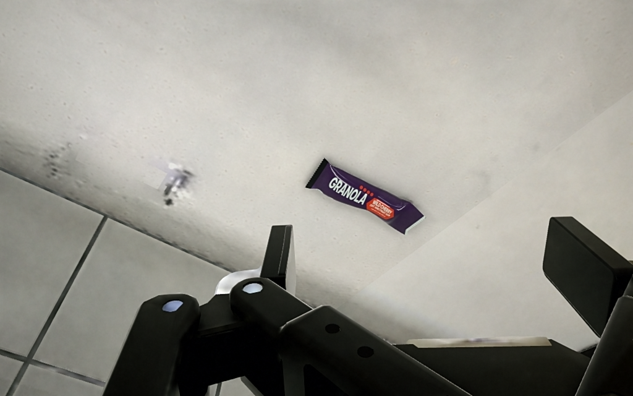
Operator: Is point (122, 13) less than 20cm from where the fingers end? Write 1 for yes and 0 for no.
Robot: 0
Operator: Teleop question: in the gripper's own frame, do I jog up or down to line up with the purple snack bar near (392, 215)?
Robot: down
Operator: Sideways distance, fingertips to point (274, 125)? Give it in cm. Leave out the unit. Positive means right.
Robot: -8.3
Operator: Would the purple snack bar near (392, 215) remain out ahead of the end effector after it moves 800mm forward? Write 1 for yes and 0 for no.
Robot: 0
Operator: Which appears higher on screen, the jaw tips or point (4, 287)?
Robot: the jaw tips
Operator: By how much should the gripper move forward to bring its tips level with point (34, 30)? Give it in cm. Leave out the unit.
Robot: 31.2
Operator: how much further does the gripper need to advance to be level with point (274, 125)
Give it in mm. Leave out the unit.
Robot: 338
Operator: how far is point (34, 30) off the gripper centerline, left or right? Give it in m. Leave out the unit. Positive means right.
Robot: -0.303
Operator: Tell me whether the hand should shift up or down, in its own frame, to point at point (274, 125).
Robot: down
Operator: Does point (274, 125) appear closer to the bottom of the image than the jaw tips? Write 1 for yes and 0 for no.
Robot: 0
